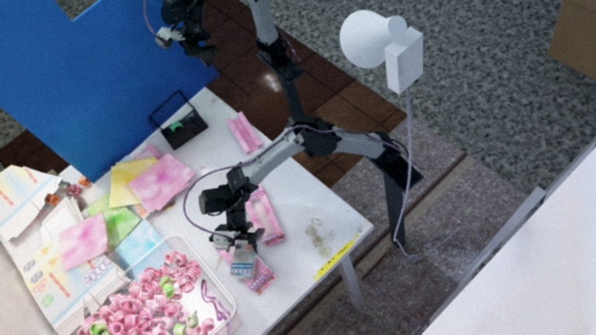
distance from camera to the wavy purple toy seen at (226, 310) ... 1.56 m
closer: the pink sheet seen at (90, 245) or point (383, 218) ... the pink sheet seen at (90, 245)
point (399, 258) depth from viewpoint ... 2.22 m
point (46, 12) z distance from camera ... 1.46 m
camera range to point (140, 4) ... 1.65 m
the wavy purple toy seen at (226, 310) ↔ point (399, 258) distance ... 0.92 m
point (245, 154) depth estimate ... 1.85 m
